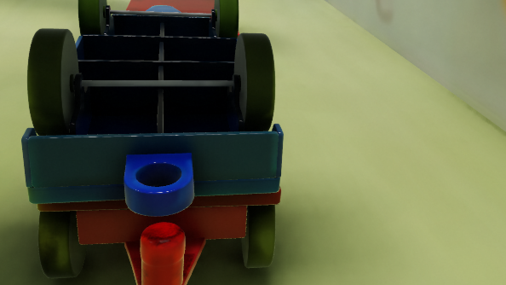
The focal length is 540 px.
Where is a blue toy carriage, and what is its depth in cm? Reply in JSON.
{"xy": [180, 121], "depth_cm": 20.0}
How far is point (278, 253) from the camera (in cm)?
21.3
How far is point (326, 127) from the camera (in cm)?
32.7
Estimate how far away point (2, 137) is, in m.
0.282
